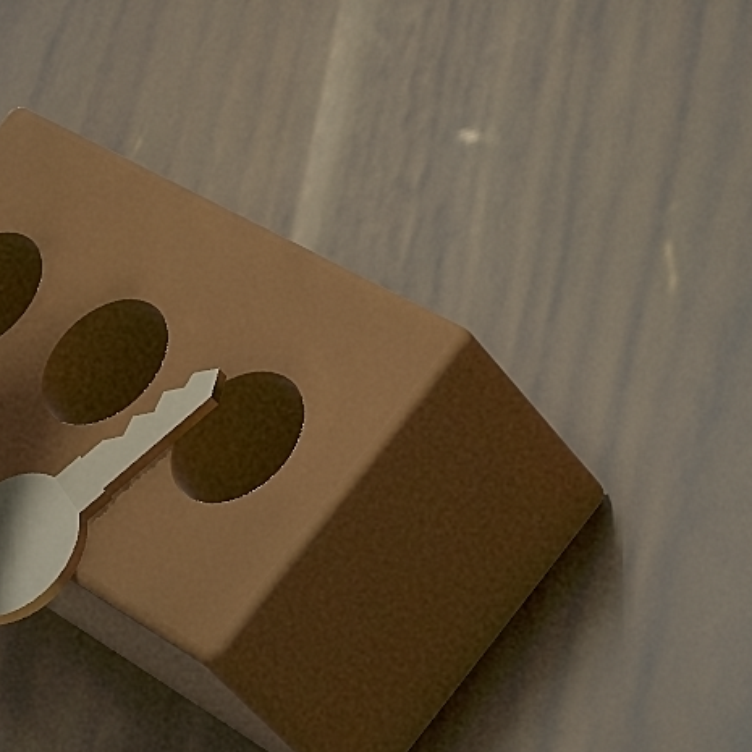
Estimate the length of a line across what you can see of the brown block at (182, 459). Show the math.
Actual size ≈ 6.1 cm
Edge pixels: (75, 625), (317, 254)
Size in pixels = √((317 - 75)² + (625 - 254)²) = 443 px
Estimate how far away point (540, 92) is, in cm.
57.9
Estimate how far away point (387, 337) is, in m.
0.51
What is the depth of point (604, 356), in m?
0.55
